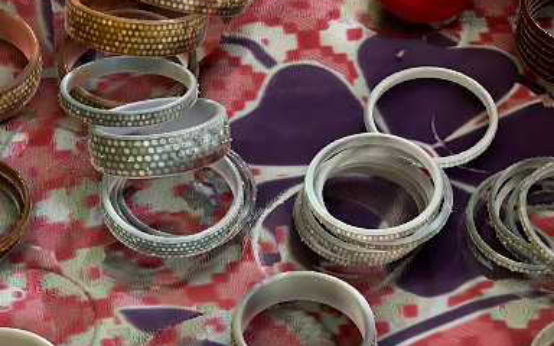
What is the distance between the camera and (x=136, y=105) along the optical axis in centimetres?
164.4

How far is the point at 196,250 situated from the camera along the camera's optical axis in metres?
1.59

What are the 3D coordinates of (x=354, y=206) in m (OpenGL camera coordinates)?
(0.036, -0.016, -1.637)

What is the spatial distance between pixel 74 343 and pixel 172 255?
6.1cm

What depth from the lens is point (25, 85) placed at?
65.43 inches

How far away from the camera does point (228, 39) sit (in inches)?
67.29

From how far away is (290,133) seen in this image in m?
1.67

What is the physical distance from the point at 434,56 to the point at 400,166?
90mm

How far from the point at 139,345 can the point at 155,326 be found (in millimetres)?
13

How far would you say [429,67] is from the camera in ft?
5.54

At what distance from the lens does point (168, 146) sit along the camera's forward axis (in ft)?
5.21

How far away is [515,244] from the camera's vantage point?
1.60 m

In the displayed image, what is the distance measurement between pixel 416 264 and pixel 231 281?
0.09m

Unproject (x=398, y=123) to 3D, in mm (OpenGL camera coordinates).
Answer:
(59, 24, -1675)

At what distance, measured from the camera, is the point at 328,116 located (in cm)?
167.9

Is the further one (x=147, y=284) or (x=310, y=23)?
(x=310, y=23)

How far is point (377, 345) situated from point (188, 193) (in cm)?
13.1

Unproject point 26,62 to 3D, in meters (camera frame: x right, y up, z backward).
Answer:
(-0.122, 0.054, -1.692)

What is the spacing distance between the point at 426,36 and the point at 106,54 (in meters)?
0.16

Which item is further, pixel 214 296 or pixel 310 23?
pixel 310 23
